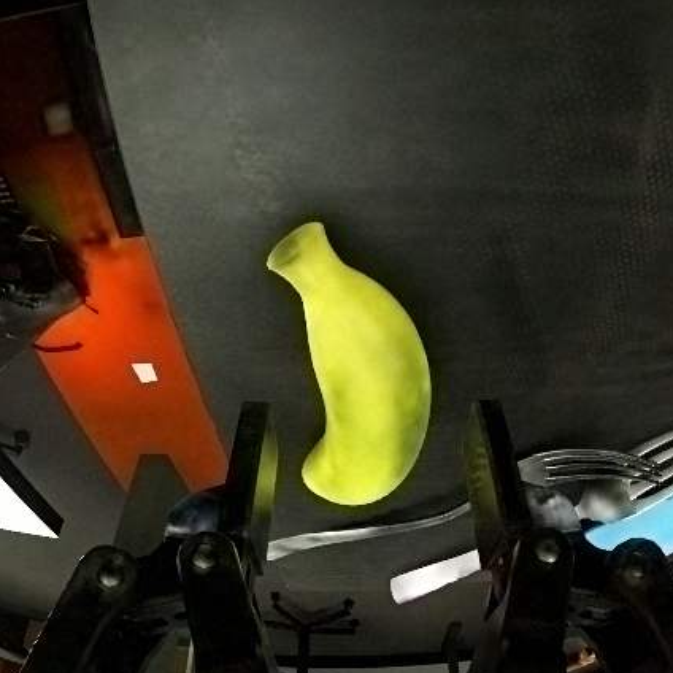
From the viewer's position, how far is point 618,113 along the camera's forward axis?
93 mm

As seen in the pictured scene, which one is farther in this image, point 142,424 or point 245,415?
point 142,424

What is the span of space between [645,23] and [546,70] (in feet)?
0.091

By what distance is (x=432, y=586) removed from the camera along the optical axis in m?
0.227

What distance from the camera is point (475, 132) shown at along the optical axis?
9.9 centimetres

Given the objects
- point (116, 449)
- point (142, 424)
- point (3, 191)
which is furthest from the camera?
point (116, 449)

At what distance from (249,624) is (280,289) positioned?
3.25 inches

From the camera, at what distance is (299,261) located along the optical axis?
104mm

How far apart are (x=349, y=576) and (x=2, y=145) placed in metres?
1.038

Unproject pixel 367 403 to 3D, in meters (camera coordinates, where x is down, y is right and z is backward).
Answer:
(0.015, 0.007, -0.112)

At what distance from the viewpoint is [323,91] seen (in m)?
0.095

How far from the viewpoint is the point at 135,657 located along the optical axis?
0.085m

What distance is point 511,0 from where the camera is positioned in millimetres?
80

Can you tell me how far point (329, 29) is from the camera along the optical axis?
0.283ft

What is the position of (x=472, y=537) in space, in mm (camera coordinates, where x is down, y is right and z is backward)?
(98, 65, -220)

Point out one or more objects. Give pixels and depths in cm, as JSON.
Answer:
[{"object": "silver fork", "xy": [537, 470], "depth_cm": 17.8}, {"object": "silver utensil", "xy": [616, 502], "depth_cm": 16.9}, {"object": "yellow banana", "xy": [370, 359], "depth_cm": 10.7}]

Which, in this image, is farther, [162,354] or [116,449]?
[116,449]

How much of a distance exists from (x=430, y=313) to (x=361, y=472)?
0.154ft
